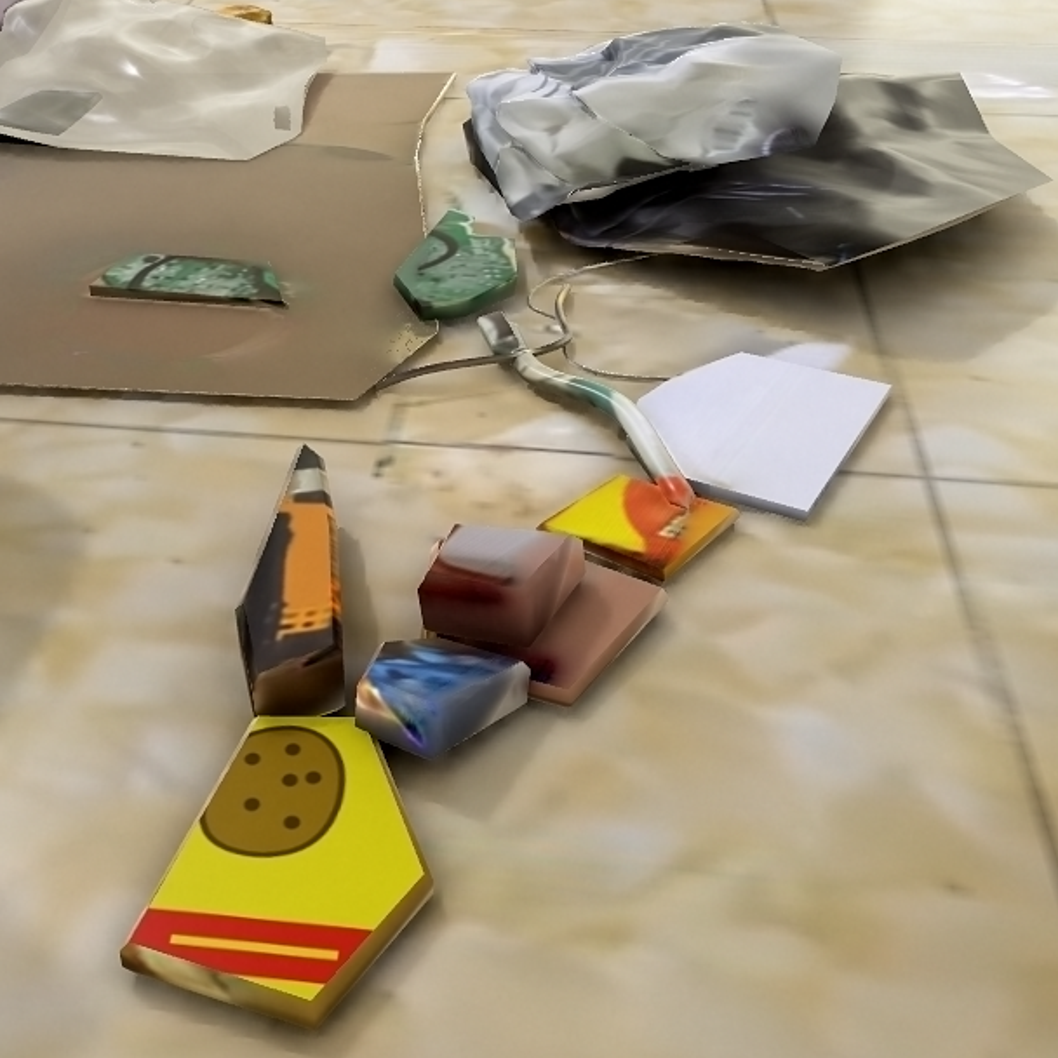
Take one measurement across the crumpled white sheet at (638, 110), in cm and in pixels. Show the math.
Physical size ≈ 19.5 cm
Endpoints: (482, 151), (841, 59)
Size in pixels = sqrt((841 - 482)^2 + (151 - 59)^2) = 371 px
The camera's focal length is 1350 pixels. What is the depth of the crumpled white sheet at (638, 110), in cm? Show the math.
Distance = focal length * physical size / size in pixels = 1350 * 19.5 / 371 = 71.0 cm
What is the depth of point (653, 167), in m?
0.706
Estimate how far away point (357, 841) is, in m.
0.396
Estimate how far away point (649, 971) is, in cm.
37.3
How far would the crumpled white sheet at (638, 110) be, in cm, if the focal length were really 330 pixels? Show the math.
Distance = focal length * physical size / size in pixels = 330 * 19.5 / 371 = 17.3 cm
